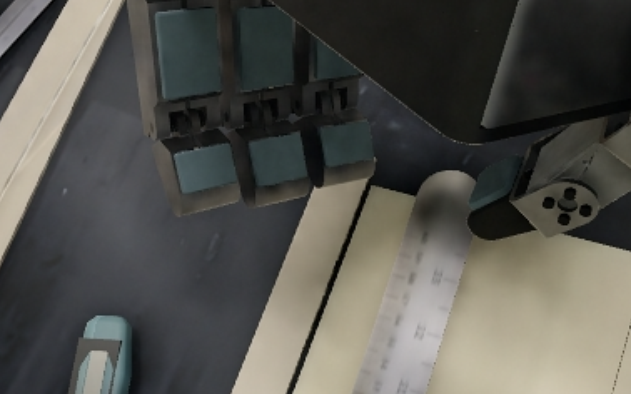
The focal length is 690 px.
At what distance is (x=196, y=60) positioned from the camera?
0.24 m

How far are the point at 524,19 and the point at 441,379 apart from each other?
223mm

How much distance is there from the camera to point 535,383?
0.926 feet

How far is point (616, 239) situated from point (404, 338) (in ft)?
0.33

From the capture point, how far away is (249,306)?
0.33 metres

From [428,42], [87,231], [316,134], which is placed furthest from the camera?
[87,231]

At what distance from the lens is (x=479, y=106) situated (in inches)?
3.92

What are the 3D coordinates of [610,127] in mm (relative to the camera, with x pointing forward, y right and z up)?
(215, 89, 21)

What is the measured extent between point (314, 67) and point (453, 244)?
102mm

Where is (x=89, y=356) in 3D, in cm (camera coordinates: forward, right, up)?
(31.8, -10.8, -7.6)

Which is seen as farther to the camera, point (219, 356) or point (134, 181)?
point (134, 181)

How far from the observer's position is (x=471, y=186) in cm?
31.9

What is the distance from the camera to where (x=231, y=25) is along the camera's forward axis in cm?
25.1

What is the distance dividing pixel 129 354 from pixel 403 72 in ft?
0.83

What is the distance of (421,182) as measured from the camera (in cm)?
33.0

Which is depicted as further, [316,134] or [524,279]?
[524,279]

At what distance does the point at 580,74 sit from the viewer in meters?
0.11
